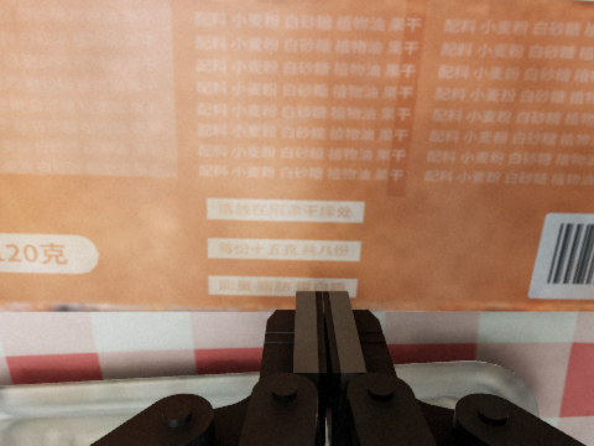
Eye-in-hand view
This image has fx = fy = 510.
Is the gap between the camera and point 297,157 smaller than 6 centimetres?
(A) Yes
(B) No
(B)
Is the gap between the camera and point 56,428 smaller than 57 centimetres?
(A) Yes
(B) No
(A)
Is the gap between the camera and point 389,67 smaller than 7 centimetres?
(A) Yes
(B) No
(B)
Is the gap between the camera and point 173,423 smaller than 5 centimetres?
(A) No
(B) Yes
(A)
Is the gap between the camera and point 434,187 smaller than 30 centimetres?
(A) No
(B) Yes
(B)
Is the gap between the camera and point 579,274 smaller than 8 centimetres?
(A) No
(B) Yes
(A)
